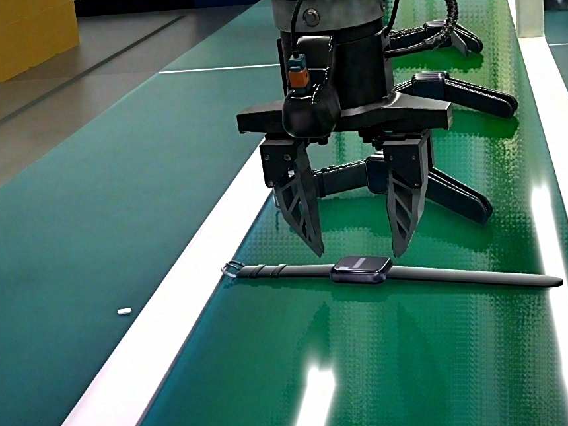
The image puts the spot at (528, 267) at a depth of 85 centimeters.
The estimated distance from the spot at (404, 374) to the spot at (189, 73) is 118 centimeters.
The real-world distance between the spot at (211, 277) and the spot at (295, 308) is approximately 9 centimeters.
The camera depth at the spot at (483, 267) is 85 centimeters.
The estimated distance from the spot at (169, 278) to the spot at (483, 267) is 23 centimeters.
